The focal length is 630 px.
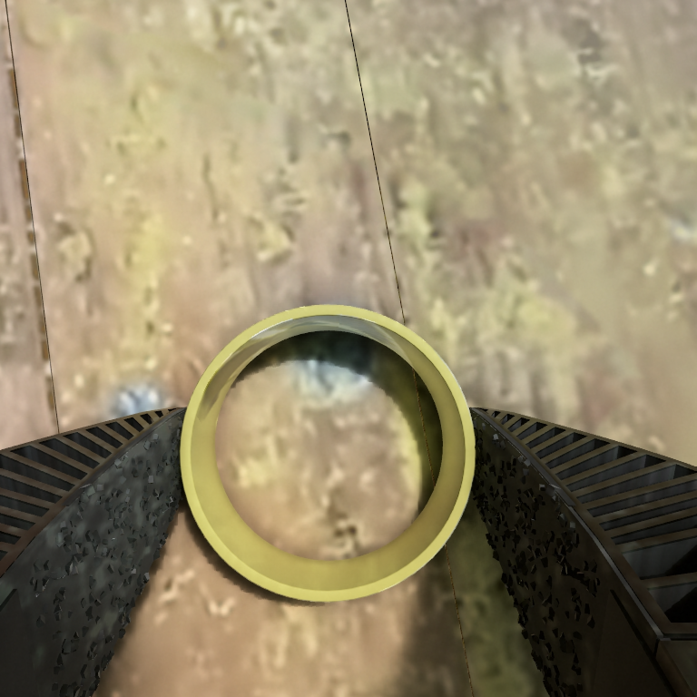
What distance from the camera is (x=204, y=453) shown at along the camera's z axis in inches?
4.76

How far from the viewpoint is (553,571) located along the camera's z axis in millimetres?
83

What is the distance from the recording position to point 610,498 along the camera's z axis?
0.08 meters

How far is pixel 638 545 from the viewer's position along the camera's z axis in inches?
2.75

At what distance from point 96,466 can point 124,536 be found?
0.47 inches

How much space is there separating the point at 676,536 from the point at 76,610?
73mm

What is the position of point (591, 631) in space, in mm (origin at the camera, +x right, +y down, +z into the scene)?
(28, 32, 72)

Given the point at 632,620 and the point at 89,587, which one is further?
the point at 89,587

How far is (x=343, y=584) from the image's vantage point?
0.11 m

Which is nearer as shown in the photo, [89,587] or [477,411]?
[89,587]

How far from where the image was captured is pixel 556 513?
8.1cm

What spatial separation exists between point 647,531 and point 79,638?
7.2 cm

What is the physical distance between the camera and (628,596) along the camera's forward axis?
0.206 feet

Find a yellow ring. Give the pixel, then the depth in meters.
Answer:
(231, 538), 0.114 meters

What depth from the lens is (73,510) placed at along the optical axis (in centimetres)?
7.9

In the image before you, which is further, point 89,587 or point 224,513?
point 224,513

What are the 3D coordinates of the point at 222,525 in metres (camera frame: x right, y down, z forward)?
(-0.023, 0.032, 0.115)

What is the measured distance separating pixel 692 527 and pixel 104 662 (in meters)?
0.08
